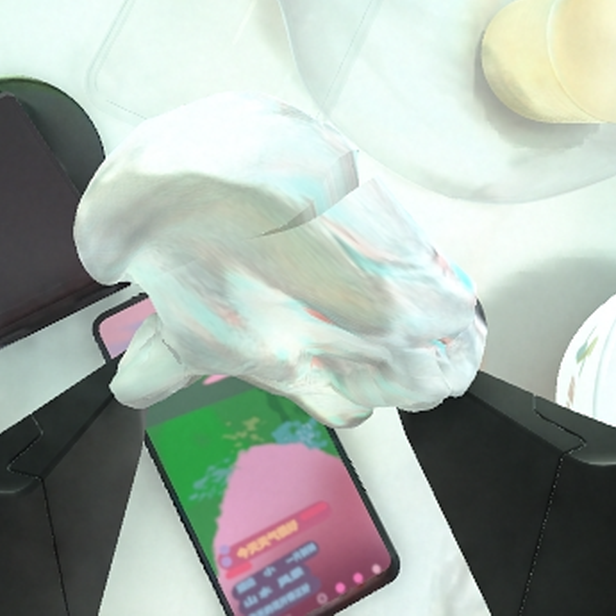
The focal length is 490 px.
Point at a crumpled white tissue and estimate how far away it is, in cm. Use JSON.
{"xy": [318, 252], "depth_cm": 8.8}
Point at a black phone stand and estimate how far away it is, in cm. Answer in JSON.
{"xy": [16, 270], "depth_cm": 19.2}
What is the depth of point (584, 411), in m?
0.17
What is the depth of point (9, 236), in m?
0.18
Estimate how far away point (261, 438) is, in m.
0.22
